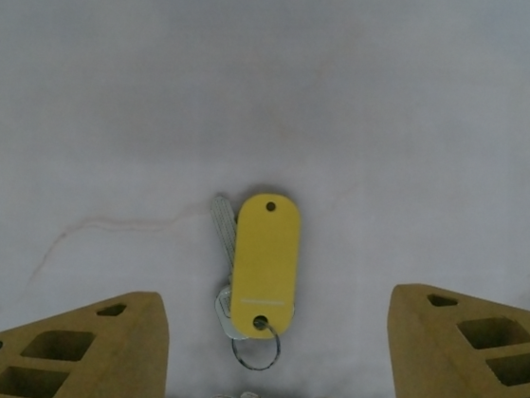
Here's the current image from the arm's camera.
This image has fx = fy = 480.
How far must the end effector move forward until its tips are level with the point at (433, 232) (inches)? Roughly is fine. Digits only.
3

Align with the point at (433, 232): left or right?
right

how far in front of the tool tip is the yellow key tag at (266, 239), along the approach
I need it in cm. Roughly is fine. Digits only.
6

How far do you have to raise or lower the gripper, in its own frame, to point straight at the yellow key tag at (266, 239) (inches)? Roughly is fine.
down by 1

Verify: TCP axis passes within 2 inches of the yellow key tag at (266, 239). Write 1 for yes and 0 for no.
1

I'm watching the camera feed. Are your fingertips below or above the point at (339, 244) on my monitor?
below

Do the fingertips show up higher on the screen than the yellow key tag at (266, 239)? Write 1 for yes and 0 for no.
0

